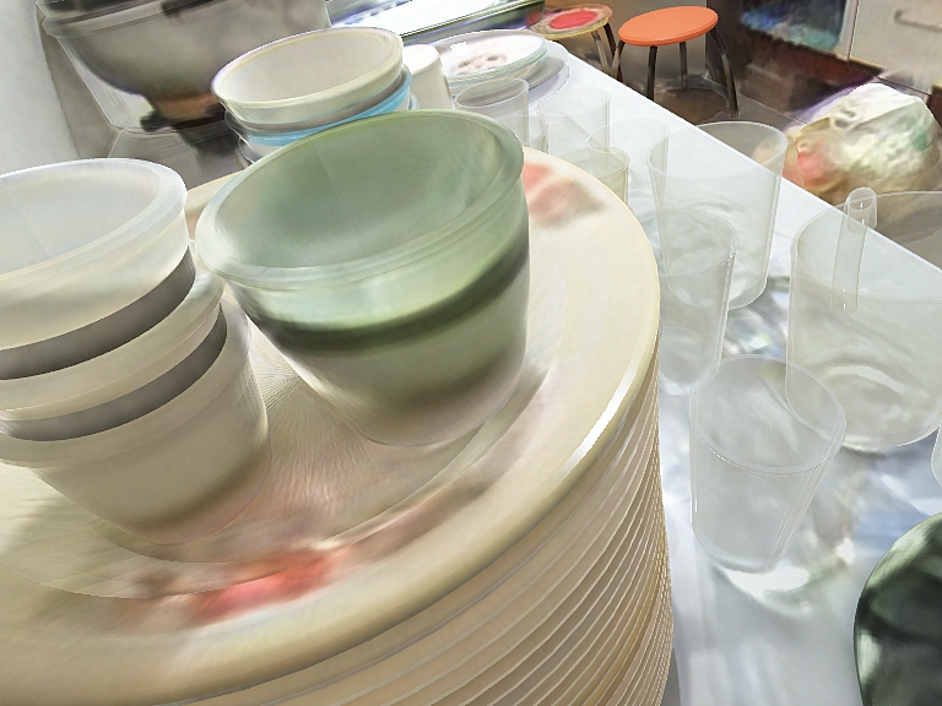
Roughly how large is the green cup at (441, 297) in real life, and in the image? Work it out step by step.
Actual size ≈ 7.8 cm
Endpoints: (306, 136), (516, 387)
Size in pixels = √((516 − 306)² + (387 − 136)²) = 327 px
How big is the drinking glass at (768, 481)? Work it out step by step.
Actual size ≈ 8.8 cm
Endpoints: (764, 355), (771, 564)
Size in pixels = √((771 − 764)² + (564 − 355)²) = 209 px
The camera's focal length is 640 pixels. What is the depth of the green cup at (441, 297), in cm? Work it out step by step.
Depth = focal length × actual size ÷ size in pixels = 640 × 7.8 ÷ 327 = 15.3 cm
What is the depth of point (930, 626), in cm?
23.2
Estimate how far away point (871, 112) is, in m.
1.494
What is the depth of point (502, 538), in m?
0.104
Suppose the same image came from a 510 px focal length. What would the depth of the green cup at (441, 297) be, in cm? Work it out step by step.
Depth = focal length × actual size ÷ size in pixels = 510 × 7.8 ÷ 327 = 12.2 cm
